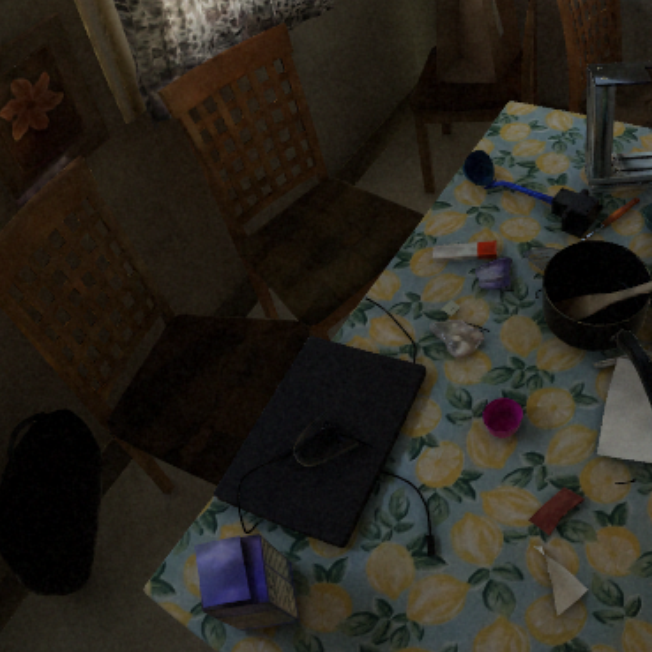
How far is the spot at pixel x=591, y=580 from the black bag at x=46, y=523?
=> 126.3 cm
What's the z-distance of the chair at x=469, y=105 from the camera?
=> 201.6 cm
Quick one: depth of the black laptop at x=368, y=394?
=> 99.2 cm
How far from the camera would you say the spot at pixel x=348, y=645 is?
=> 76.9 cm
